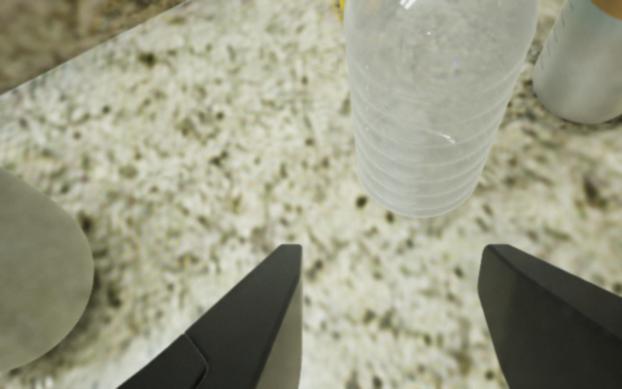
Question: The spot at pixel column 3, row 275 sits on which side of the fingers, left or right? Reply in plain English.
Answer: With the gripper as reference, the spot at pixel column 3, row 275 sits to the left.

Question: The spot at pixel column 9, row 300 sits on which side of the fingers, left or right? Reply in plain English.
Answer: With the gripper as reference, the spot at pixel column 9, row 300 sits to the left.

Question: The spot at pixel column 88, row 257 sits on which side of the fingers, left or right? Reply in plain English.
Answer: With the gripper as reference, the spot at pixel column 88, row 257 sits to the left.

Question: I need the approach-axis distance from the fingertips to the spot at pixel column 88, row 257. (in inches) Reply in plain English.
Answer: Counting only the direction the gripper points, the spot at pixel column 88, row 257 is ahead of the jaw tips by 5.0 inches.

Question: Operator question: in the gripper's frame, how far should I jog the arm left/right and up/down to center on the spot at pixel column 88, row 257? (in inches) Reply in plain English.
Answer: Aligning the claw with the spot at pixel column 88, row 257 in gripper coordinates takes 4.8 inches to the left and 2.8 inches down.

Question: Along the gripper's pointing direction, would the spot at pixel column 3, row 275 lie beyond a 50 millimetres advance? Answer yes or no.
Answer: Yes

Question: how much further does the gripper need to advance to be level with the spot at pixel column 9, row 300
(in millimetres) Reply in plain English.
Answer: Counting only the direction the gripper points, the spot at pixel column 9, row 300 is ahead of the jaw tips by 77 millimetres.

